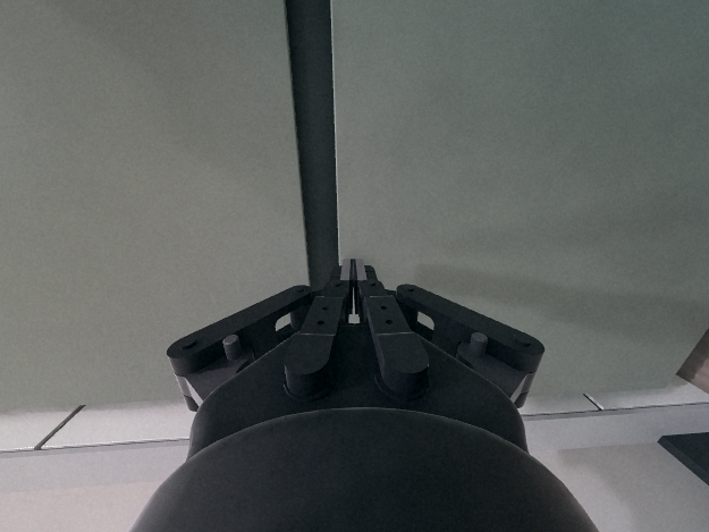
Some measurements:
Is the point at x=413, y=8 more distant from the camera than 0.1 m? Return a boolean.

True

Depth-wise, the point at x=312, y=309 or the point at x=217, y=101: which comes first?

Closer: the point at x=312, y=309

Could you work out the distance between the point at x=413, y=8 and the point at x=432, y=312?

About 0.164 m apart.

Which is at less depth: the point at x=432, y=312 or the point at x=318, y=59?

Looks like the point at x=432, y=312.

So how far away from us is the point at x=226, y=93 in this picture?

Roughly 0.152 m from the viewpoint.

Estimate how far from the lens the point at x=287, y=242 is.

That's 0.195 m.

